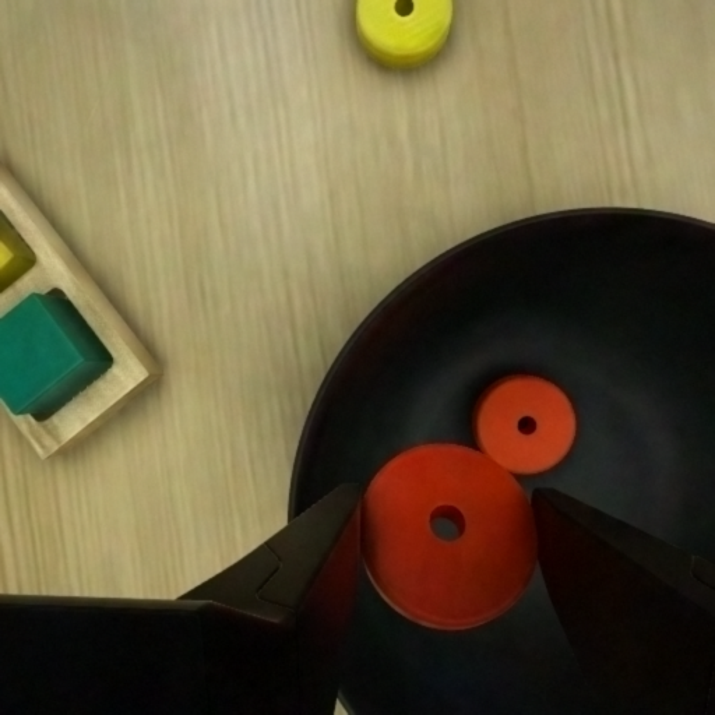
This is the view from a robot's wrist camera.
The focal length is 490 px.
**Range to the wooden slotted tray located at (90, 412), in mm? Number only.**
190

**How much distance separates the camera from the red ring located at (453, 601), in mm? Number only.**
93

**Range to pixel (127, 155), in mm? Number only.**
206

